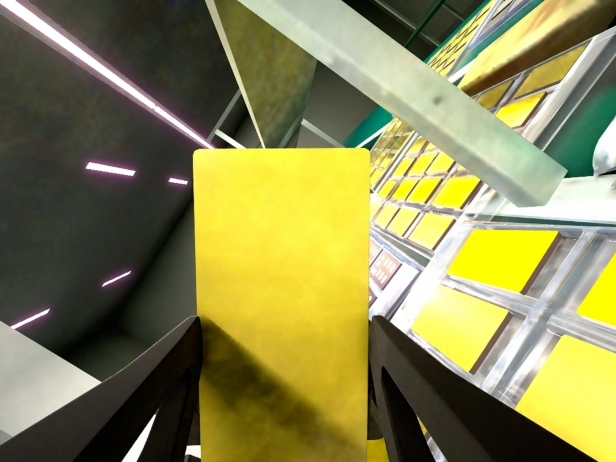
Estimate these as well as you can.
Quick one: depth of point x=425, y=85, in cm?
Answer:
About 36.0 cm.
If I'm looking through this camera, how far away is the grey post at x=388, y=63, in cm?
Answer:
35.6 cm, roughly.
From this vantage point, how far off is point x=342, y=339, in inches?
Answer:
Approximately 4.3 in.
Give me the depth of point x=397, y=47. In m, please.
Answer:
Depth: 0.356 m.
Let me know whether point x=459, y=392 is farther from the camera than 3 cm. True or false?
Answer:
true
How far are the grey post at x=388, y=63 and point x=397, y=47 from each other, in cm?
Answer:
Straight line: 1.9 cm.
